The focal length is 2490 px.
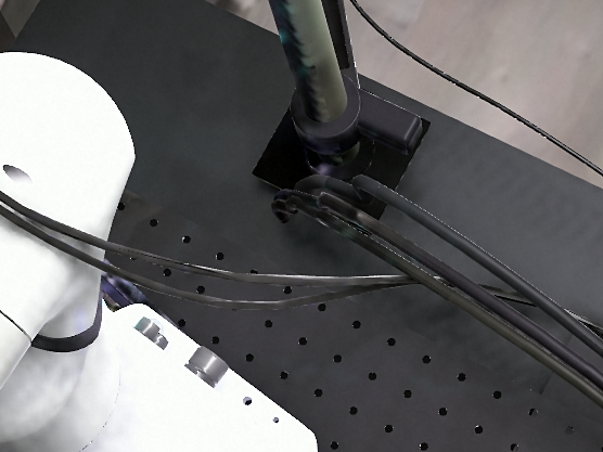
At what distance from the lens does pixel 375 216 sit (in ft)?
5.32

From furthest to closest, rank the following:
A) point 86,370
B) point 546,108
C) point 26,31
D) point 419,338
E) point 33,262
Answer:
point 546,108 → point 26,31 → point 419,338 → point 86,370 → point 33,262

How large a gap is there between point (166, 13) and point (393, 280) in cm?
28.4

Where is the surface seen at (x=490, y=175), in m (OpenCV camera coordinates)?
(0.124, -0.033, 1.630)

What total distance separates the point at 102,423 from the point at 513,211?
13.76 inches

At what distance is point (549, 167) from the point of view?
1.63 meters

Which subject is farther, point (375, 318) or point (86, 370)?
point (375, 318)

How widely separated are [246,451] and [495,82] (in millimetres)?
1182

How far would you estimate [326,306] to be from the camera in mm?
1601

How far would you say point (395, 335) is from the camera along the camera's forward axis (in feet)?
5.21

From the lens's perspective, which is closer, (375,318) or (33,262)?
(33,262)

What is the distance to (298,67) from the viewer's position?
1.49 m

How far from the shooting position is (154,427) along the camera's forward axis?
1449mm

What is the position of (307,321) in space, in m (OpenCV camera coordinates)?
(0.004, 0.061, 1.599)

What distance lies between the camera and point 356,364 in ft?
5.20

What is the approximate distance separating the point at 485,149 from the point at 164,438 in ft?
1.06

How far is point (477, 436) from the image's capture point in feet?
5.12

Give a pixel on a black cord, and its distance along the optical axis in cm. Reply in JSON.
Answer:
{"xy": [509, 333], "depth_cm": 151.3}
